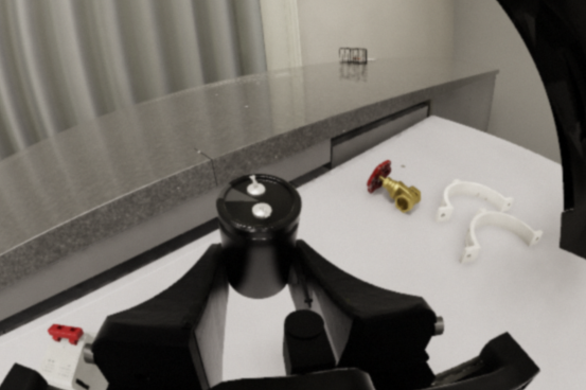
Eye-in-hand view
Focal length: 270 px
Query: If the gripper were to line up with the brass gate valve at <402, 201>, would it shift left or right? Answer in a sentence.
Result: To line up with the brass gate valve at <402, 201>, the gripper must shift right.
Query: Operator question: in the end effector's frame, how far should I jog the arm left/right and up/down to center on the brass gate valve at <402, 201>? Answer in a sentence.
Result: The in-plane displacement from the gripper axis to the brass gate valve at <402, 201> amounts to 19.8 centimetres right and 4.7 centimetres down.
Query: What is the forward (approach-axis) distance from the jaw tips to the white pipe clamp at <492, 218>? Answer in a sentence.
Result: The along-axis distance from the fingertips to the white pipe clamp at <492, 218> works out to 11.5 centimetres.
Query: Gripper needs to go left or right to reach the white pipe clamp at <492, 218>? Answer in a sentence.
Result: The white pipe clamp at <492, 218> is positioned to the gripper's right.
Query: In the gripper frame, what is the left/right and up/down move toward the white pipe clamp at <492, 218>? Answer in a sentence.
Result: The sideways and vertical offset from the gripper's axis to the white pipe clamp at <492, 218> is 31.0 centimetres right and 4.7 centimetres down.
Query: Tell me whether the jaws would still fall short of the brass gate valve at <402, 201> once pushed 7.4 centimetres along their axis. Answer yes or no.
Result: yes
